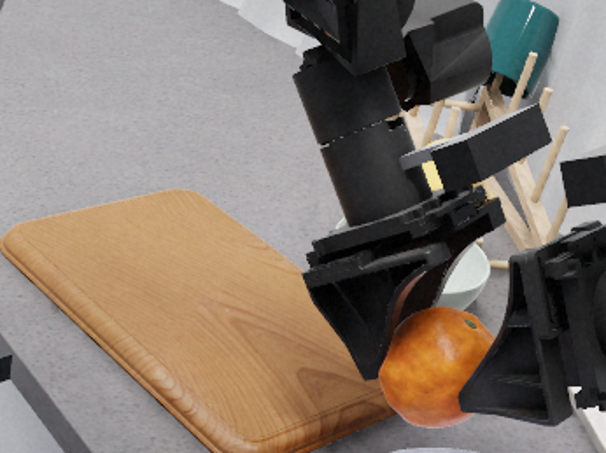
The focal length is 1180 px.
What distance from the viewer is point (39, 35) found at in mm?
1416

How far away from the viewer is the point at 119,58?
1.41 meters

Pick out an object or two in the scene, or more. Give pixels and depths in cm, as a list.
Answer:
- brown wooden cutting board (291, 399): 86.7 cm
- orange (414, 376): 74.4 cm

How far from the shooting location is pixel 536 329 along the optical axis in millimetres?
669

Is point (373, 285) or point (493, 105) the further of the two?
point (493, 105)

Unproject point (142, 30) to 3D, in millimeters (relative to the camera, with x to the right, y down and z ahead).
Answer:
(-204, -249, 1503)

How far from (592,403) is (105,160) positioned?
0.64m

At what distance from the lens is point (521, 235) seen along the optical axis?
3.942ft

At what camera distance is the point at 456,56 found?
0.76 metres

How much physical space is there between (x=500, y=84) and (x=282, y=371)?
1.777ft

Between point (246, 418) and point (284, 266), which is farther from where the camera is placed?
point (284, 266)

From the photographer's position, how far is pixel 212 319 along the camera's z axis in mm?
936

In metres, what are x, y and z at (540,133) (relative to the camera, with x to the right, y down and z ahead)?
(0.142, -0.055, 0.724)

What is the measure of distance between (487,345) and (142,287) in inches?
12.56

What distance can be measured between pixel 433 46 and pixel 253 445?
0.971 feet

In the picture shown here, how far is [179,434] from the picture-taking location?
0.83 meters

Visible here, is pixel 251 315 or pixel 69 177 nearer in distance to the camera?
pixel 251 315

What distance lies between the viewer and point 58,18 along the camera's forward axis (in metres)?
1.48
